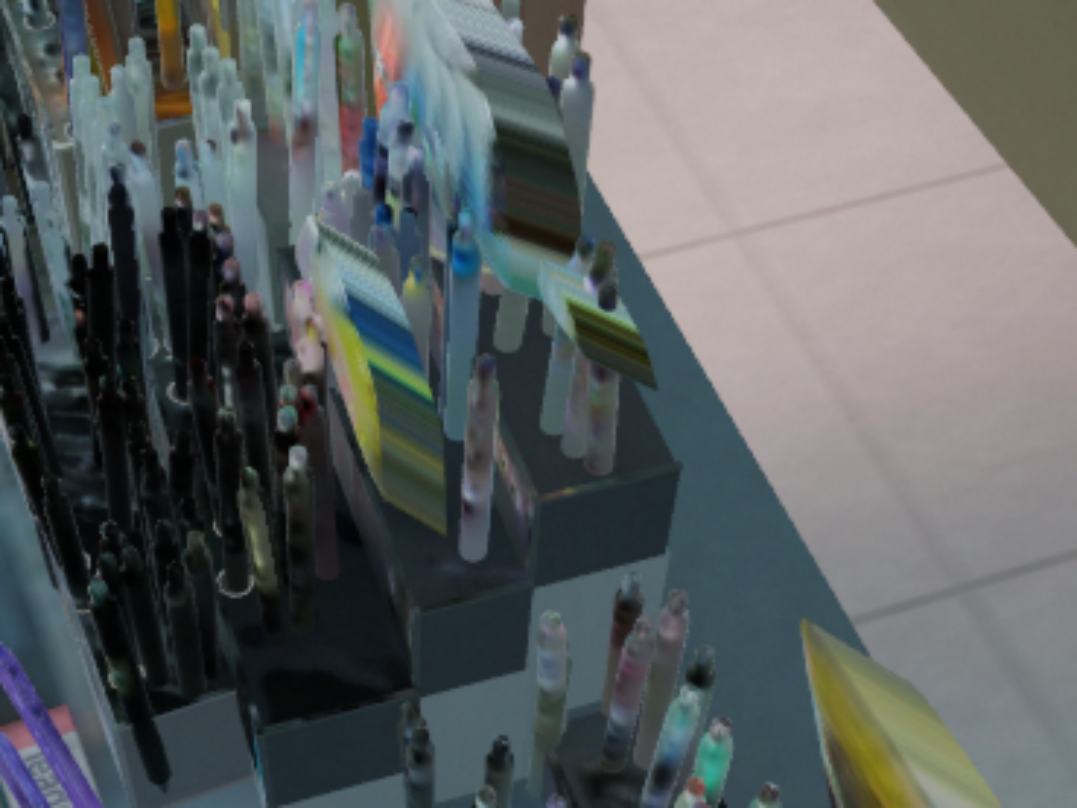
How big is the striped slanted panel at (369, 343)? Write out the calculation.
Actual size ≈ 10.8 cm
Edges: (331, 227), (431, 527)
Apparent size = √((431 − 331)² + (527 − 227)²) = 316 px
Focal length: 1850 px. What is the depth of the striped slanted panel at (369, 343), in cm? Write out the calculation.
Distance from the camera = focal length × actual size / apparent size = 1850 × 10.8 / 316 = 63.2 cm
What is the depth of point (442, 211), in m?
0.621
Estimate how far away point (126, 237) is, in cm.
68.4
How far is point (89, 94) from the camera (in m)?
0.699
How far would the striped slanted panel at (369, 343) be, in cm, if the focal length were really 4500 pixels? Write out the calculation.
Distance from the camera = focal length × actual size / apparent size = 4500 × 10.8 / 316 = 153.8 cm
